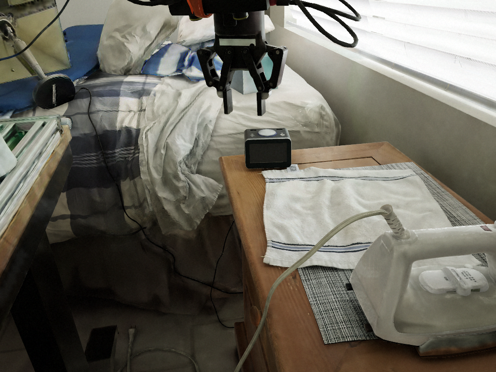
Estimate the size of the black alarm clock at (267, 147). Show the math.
Actual span ≈ 9.9 cm
Opposite edges: (244, 149), (291, 147)
Span in pixels = √((291 − 244)² + (149 − 147)²) = 47 px
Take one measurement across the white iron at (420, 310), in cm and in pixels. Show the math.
Actual span ≈ 13.8 cm
Opposite edges: (420, 229), (420, 357)
Span in pixels = 357 − 229 = 128 px
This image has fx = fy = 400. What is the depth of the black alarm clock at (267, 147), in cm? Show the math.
Depth = focal length × actual span / span in pixels = 400 × 9.9 / 47 = 84.3 cm
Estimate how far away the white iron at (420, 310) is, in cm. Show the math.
Depth = focal length × actual span / span in pixels = 400 × 13.8 / 128 = 43.1 cm
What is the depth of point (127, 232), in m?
1.158
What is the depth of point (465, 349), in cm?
42.6
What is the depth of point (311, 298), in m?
0.515
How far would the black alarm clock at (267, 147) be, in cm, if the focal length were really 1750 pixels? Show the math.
Depth = focal length × actual span / span in pixels = 1750 × 9.9 / 47 = 368.6 cm
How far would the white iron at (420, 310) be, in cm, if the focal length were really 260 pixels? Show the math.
Depth = focal length × actual span / span in pixels = 260 × 13.8 / 128 = 28.0 cm
